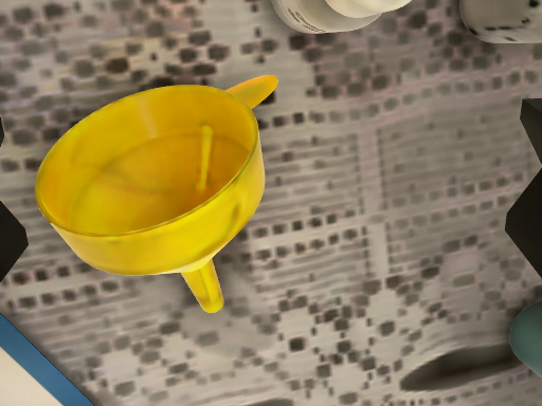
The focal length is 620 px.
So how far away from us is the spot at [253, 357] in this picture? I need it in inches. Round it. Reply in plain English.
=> Looking through the camera, the spot at [253, 357] is about 8 inches away.
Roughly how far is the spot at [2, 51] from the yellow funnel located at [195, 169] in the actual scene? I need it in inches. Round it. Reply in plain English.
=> The spot at [2, 51] and the yellow funnel located at [195, 169] are 2 inches apart.
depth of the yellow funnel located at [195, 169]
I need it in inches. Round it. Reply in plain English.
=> The yellow funnel located at [195, 169] is at a depth of 7 inches.
